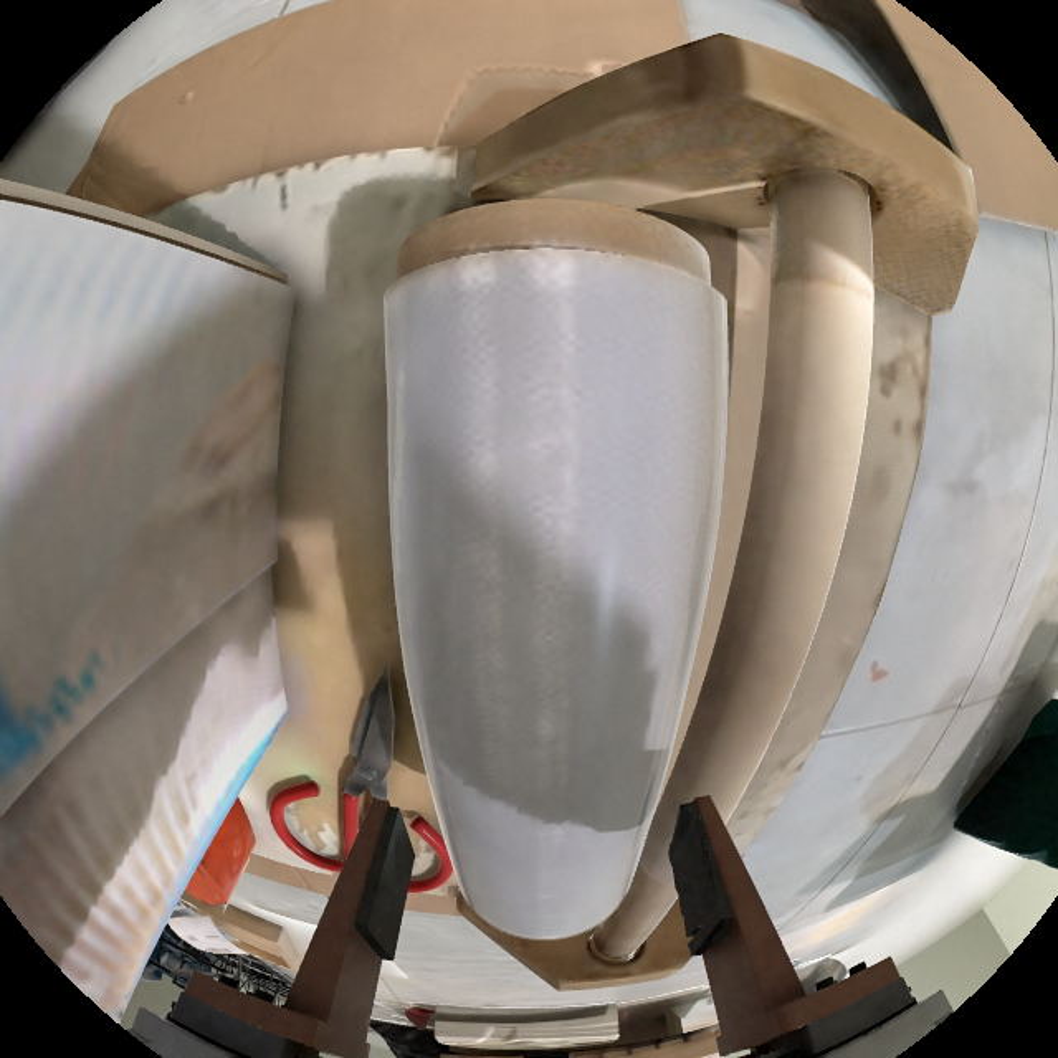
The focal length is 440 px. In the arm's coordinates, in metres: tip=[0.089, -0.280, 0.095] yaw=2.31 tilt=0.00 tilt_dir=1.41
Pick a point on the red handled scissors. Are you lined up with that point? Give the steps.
Red handled scissors: at (372, 754)
Where the gripper would land: (541, 823)
Error right in the image: about -0.074 m
Error up in the image: about -0.042 m (measured in the arm's xy plane; from this camera angle, the point appears above the landing spot)
Image right, in the arm's axes = (cos(yaw), sin(yaw)) = (cos(2.31), sin(2.31)) = (-0.674, 0.739)
Image up, in the arm's axes = (-sin(yaw), cos(yaw)) = (-0.739, -0.674)
Move = error right * image right + error up * image up = -0.074 * (-0.674, 0.739) + (-0.042) * (-0.739, -0.674) = (0.081, -0.026) m
New position = tip + move = (0.089, -0.280) + (0.081, -0.026) = (0.170, -0.306) m
Length of the move = sqrt(0.081^2 + (-0.026)^2) = 0.085 m
Lined up (within 0.02 m)? 0.085 >= 0.02, so no
